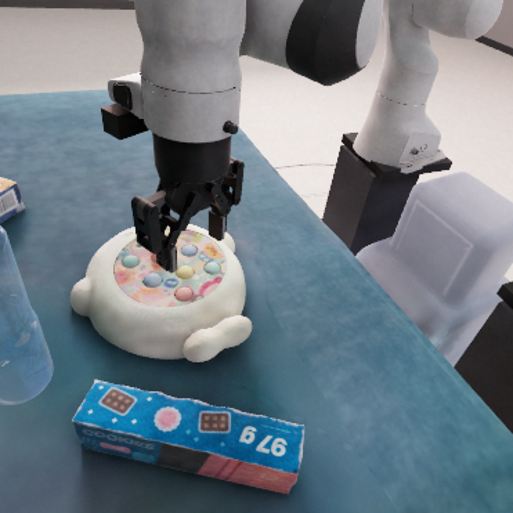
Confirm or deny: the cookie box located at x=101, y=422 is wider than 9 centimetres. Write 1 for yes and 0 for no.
0
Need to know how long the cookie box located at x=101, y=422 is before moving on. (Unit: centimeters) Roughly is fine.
Roughly 21 centimetres.
